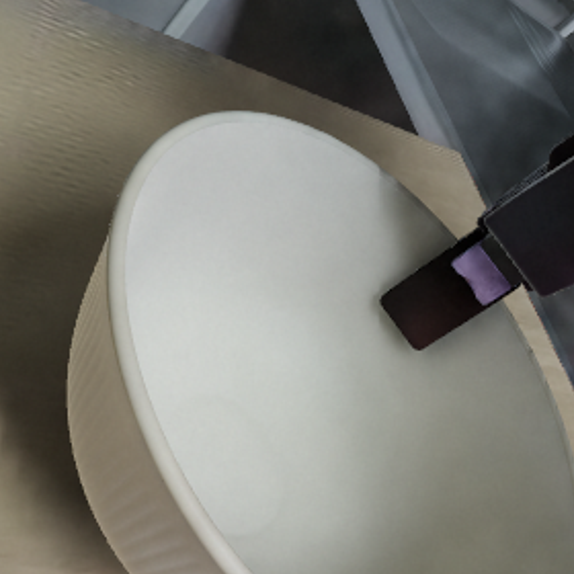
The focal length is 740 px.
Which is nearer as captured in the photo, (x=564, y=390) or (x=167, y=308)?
(x=167, y=308)

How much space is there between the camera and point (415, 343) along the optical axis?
24.2cm

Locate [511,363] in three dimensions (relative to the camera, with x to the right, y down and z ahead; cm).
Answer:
(6.9, 2.4, 23.3)

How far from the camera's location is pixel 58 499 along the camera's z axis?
209 millimetres

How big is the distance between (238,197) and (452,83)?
1.641 feet

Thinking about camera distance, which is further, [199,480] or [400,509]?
[400,509]

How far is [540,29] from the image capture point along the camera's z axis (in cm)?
103.3

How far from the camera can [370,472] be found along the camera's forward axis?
240 millimetres

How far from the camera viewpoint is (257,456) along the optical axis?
0.228 m

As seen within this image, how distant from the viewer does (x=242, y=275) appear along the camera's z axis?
0.781ft

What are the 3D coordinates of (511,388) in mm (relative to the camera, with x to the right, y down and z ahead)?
(68, 31, 231)

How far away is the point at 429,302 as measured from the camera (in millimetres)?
238

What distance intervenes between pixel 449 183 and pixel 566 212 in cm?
35.5

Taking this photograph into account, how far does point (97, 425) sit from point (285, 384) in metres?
0.110

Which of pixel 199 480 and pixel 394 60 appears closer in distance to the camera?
pixel 199 480

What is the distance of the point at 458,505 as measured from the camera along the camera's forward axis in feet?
0.734
